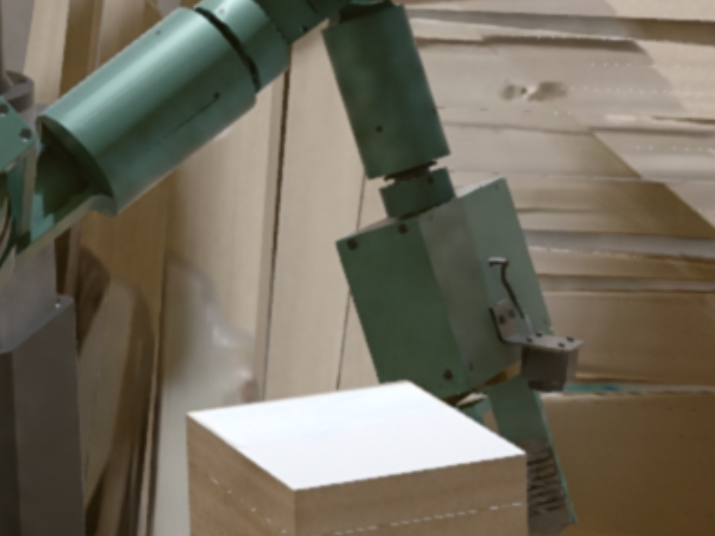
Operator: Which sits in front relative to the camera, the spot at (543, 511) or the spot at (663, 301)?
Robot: the spot at (543, 511)
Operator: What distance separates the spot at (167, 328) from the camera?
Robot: 3.29 m
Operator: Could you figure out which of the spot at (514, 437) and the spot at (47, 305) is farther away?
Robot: the spot at (47, 305)
